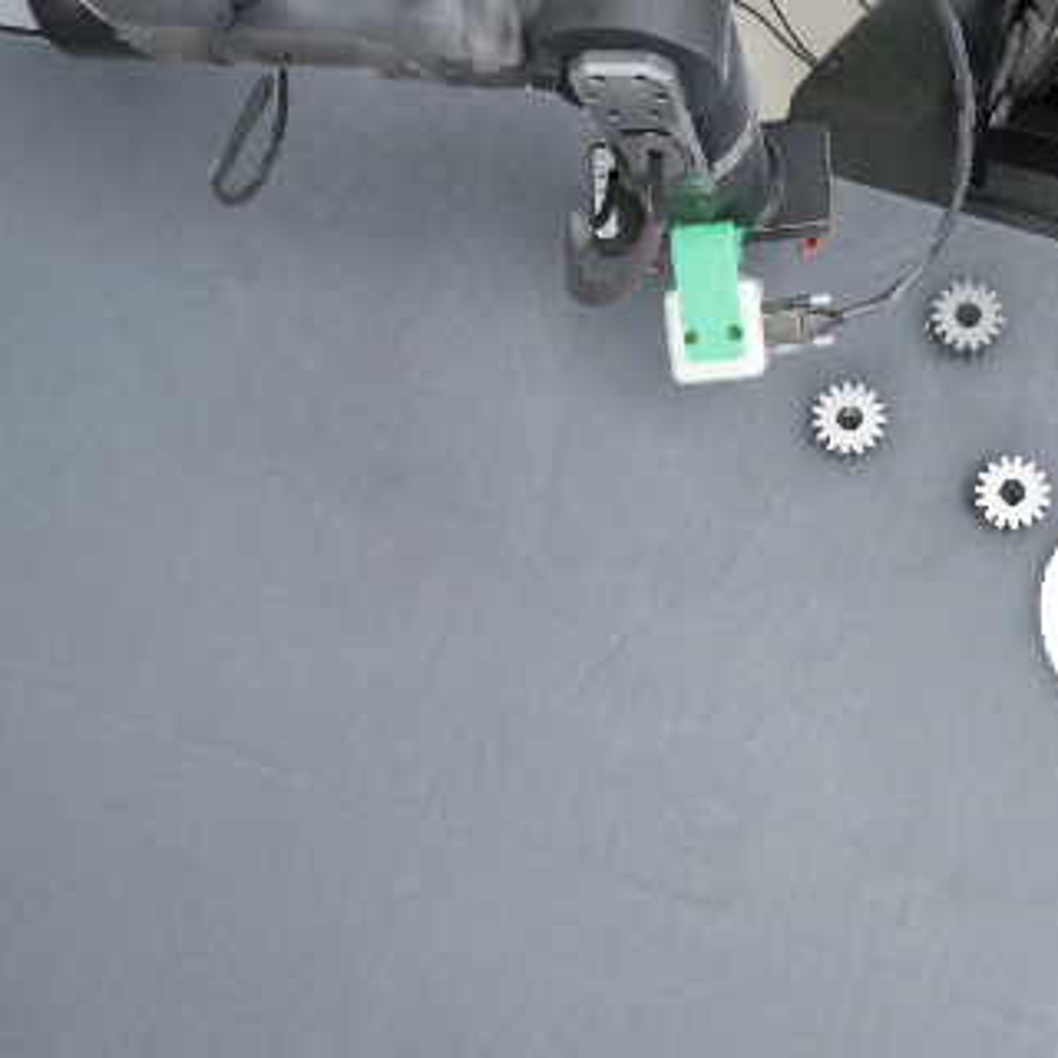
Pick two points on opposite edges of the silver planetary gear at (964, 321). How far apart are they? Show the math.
Actual size ≈ 4.2 cm
Edge pixels: (929, 313), (1001, 330)
Size in pixels = √((1001 − 929)² + (330 − 313)²) = 74 px
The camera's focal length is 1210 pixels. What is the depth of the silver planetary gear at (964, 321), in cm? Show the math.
Depth = focal length × actual size / size in pixels = 1210 × 4.2 / 74 = 68.7 cm
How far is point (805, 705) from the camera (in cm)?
69.6
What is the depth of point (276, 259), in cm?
75.5
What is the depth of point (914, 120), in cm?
135.2
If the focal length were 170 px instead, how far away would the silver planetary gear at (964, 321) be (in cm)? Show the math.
Depth = focal length × actual size / size in pixels = 170 × 4.2 / 74 = 9.6 cm
